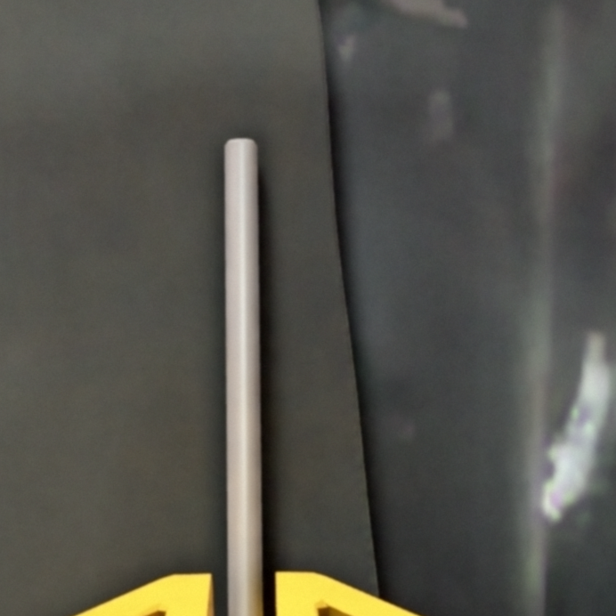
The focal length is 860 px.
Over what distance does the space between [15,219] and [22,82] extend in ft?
0.051

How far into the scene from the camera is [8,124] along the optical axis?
9.3 cm

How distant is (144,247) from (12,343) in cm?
1.8

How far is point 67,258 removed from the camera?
9.5 centimetres

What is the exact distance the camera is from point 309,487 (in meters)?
0.099

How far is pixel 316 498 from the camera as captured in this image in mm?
100

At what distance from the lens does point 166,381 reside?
0.097m

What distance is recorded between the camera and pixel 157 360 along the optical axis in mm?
96

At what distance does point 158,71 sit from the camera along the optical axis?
95mm

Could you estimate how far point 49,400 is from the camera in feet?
0.312

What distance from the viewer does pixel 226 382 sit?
0.320 feet

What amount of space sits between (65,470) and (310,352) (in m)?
0.030

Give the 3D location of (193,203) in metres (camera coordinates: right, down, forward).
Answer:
(-0.013, -0.012, 0.096)

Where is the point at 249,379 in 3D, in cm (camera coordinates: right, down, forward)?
(-0.6, 0.8, 9.3)

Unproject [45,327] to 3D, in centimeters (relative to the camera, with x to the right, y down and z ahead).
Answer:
(-2.9, 0.2, 9.5)

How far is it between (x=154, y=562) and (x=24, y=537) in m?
0.015

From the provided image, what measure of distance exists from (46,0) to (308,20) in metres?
0.030

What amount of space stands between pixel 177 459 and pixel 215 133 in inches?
1.46
